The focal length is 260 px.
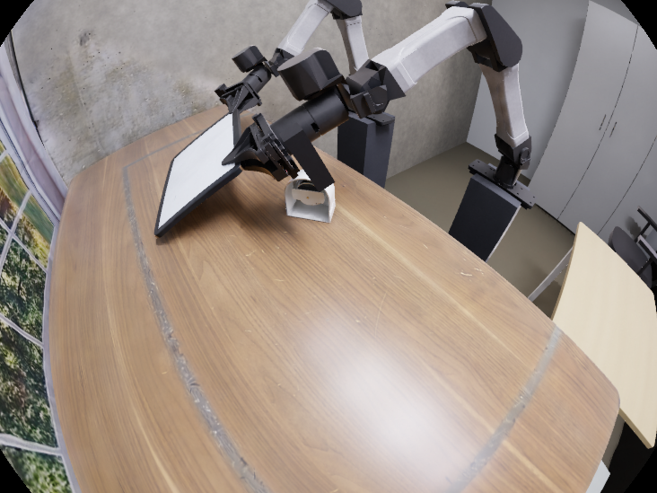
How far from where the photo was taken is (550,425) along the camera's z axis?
21.0cm

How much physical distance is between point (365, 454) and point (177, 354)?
0.876 ft

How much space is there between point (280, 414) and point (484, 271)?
1.215 feet

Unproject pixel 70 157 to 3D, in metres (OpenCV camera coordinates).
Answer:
(-0.965, -0.335, 0.613)

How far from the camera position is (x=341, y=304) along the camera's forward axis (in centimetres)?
35.3

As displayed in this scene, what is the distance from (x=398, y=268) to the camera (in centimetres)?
39.2

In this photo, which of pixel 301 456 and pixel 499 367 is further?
pixel 499 367

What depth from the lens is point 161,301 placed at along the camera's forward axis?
348 mm

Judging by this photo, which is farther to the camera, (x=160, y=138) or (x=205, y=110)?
(x=205, y=110)

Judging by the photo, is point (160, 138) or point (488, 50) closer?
point (488, 50)

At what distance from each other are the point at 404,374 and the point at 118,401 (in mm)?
386

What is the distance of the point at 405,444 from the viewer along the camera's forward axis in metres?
0.229

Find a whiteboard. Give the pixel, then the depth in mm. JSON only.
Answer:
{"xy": [195, 170], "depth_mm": 448}

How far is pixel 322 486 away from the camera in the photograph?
200 mm

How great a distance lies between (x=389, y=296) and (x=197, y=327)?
274 mm

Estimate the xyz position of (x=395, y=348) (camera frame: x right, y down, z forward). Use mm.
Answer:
(84, 129, 309)

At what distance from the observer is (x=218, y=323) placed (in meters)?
0.330

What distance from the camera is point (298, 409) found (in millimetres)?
261
